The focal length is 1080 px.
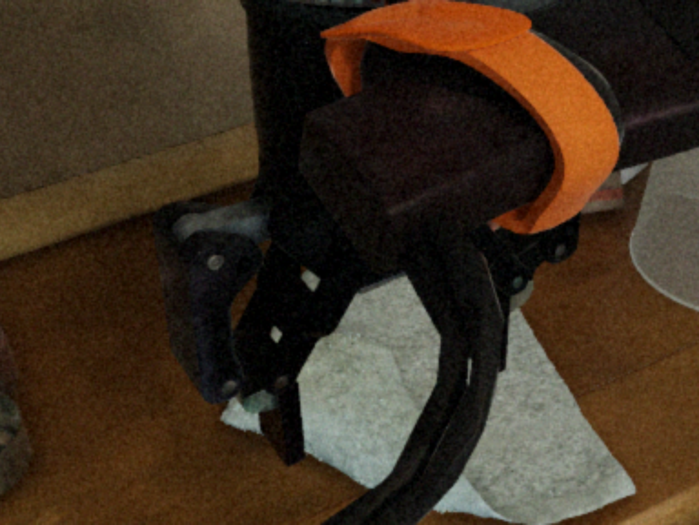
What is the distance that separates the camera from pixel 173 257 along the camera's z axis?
30.6cm

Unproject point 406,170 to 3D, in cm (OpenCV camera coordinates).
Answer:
(1.1, -1.8, 20.7)

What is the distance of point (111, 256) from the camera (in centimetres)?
73.0

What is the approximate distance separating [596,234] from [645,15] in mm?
494

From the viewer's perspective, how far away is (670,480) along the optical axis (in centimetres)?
55.3

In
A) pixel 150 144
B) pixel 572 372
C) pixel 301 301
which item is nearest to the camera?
pixel 301 301

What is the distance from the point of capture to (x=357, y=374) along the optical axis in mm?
592

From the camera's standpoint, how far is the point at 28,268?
723 mm

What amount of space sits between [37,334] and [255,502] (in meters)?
0.201

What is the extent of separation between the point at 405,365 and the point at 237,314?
118mm

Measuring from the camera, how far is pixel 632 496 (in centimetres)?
54.6

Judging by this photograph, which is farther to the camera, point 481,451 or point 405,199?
point 481,451

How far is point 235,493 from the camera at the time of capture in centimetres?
55.8

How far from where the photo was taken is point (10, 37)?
0.667 m

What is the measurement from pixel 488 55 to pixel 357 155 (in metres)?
0.032

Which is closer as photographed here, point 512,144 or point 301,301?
point 512,144

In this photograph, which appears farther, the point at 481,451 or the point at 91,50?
the point at 91,50

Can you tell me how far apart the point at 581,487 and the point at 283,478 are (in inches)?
5.99

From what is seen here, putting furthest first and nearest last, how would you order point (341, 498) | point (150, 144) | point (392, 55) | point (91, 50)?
point (150, 144) → point (91, 50) → point (341, 498) → point (392, 55)

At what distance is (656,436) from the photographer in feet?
1.894

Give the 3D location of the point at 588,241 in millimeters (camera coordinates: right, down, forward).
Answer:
(158, -14, 718)

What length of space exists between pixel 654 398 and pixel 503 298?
10.00 inches

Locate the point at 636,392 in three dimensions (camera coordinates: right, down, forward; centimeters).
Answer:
(15.9, 7.2, 60.4)
